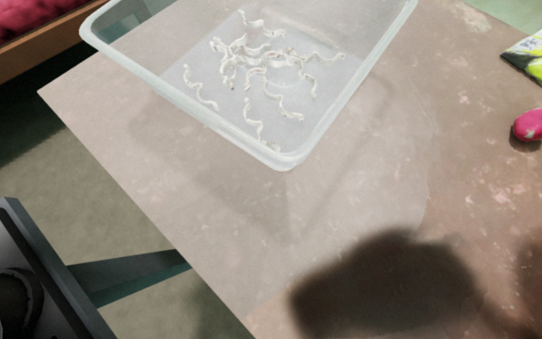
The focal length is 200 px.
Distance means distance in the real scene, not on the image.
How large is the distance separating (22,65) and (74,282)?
3.620 ft

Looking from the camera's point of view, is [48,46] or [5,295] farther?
[48,46]

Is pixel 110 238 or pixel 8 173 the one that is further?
pixel 8 173

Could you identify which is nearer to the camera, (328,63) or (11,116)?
(328,63)

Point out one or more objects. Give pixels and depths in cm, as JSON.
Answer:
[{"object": "green packet", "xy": [535, 49], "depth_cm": 25.1}]

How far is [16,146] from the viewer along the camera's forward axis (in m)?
1.07

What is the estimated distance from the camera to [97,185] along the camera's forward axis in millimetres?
961

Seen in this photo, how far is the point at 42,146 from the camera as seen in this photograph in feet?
3.47

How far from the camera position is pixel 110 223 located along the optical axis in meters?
0.89

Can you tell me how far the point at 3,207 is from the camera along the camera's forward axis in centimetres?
21.7

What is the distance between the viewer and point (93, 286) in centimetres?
24.1

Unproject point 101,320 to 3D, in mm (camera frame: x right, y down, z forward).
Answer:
(-155, 138, 193)

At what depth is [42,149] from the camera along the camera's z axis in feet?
3.44

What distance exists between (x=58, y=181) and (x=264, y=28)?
123.0 centimetres

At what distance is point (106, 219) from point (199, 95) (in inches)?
37.49

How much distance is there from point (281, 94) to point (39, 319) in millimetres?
306

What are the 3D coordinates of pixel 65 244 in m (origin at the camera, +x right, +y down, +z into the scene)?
(-0.846, 0.309, 0.872)

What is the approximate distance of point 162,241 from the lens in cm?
85.4
